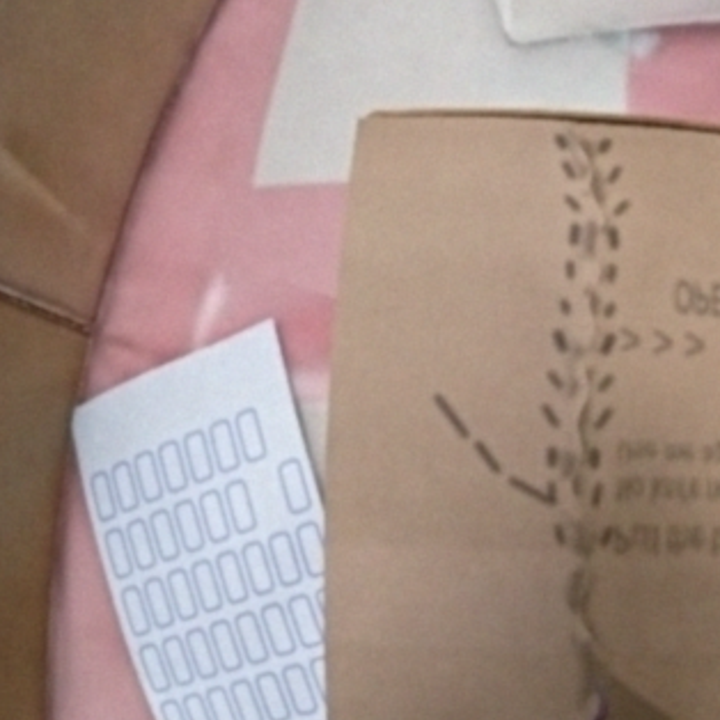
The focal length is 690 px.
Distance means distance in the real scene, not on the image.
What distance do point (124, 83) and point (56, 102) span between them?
4.8 centimetres

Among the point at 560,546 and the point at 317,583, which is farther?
the point at 317,583

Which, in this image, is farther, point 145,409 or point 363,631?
point 145,409

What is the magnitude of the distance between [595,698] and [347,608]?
2.11 inches

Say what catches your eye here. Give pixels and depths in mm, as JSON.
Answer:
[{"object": "white label sheet", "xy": [246, 595], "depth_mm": 281}]

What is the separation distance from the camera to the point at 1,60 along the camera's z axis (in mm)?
233

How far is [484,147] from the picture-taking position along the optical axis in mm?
148

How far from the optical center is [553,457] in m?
0.130

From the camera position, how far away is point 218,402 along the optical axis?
0.302 metres

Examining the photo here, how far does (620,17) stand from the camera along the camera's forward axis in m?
0.291

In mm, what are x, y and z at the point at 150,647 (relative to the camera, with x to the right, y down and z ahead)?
(-101, 122, 288)

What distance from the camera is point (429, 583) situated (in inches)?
5.16

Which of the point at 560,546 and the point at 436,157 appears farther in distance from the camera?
the point at 436,157

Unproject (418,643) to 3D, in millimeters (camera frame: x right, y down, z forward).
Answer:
(10, 56, 129)

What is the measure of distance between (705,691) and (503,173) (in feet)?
0.386

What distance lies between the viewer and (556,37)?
30.5 cm

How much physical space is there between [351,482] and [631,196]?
0.084 m

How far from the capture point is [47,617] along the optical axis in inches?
11.97
